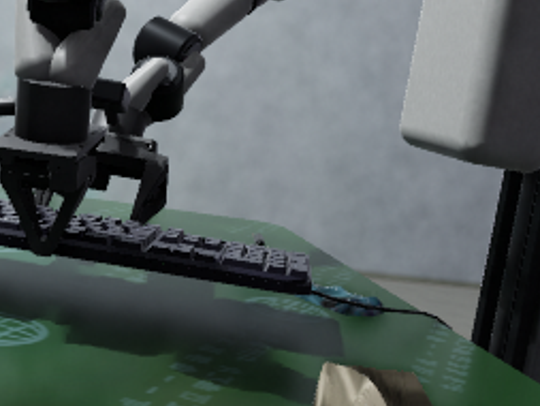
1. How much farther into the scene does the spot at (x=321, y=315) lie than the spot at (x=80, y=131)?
Roughly 191 mm.
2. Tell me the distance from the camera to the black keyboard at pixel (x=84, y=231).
Approximately 774 mm.
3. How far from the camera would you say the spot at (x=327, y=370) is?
Maybe 614 mm.
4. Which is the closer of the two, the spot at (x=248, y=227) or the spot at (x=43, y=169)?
The spot at (x=43, y=169).
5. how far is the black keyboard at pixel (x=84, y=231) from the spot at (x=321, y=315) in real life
About 248 mm apart.
